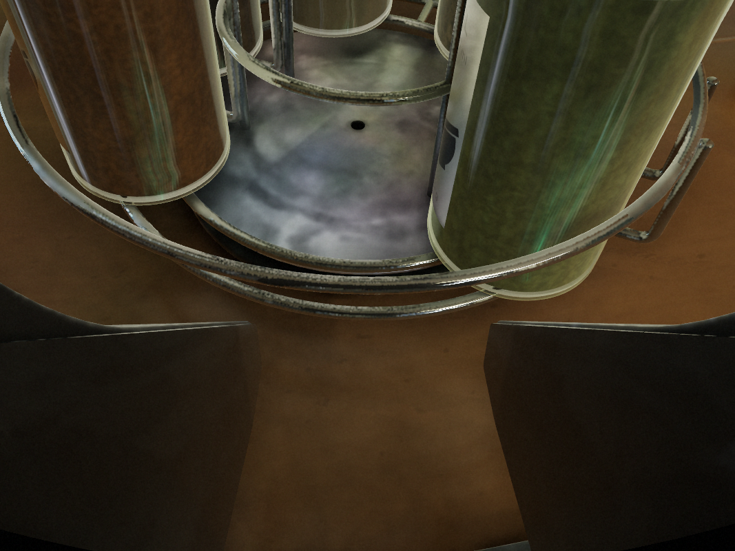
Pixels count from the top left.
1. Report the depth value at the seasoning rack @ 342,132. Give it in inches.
7.8 in
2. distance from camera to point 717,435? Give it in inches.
1.9 in
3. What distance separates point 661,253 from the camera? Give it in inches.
7.5 in
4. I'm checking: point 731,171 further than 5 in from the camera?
yes
